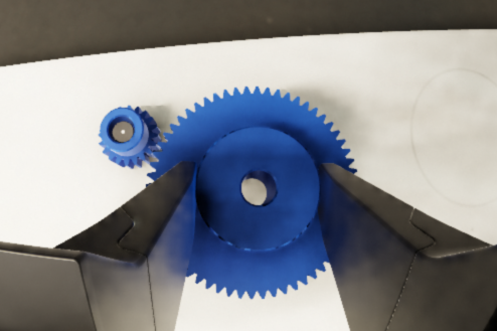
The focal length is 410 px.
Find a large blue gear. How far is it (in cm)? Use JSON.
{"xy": [264, 150], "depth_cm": 10.8}
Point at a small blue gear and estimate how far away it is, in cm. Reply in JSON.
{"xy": [146, 125], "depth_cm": 14.7}
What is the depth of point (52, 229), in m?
0.147
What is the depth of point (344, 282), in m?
0.086
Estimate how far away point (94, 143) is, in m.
0.156
